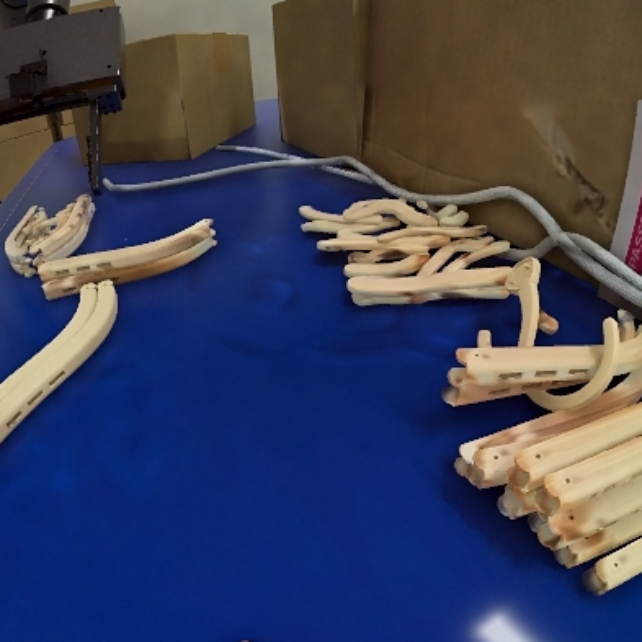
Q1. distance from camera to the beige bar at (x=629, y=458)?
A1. 9 cm

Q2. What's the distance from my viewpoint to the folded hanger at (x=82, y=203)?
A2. 32 cm

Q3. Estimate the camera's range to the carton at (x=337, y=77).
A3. 37 cm

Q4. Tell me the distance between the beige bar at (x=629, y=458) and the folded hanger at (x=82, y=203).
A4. 41 cm

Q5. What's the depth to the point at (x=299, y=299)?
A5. 22 cm

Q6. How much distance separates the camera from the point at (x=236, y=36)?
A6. 53 cm

